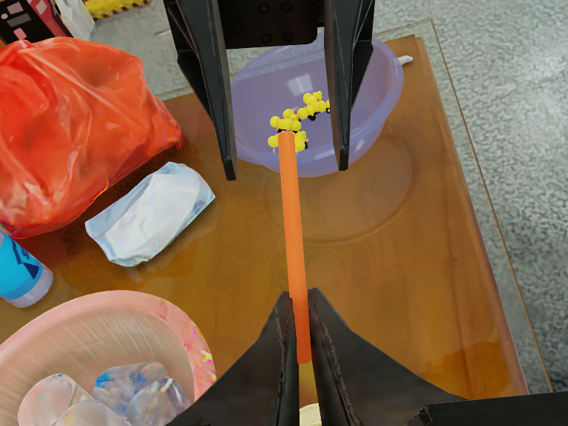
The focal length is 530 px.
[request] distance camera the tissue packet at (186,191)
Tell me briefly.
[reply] The tissue packet at (186,191) sits 0.656 metres from the camera.
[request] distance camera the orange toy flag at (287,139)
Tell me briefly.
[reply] The orange toy flag at (287,139) sits 0.139 metres from the camera.
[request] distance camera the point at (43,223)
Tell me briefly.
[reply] The point at (43,223) sits 0.648 metres from the camera.
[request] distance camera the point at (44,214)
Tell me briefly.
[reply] The point at (44,214) sits 0.633 metres from the camera.
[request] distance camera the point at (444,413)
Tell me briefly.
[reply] The point at (444,413) sits 0.030 metres from the camera.
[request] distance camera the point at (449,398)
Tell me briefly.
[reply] The point at (449,398) sits 0.068 metres from the camera.
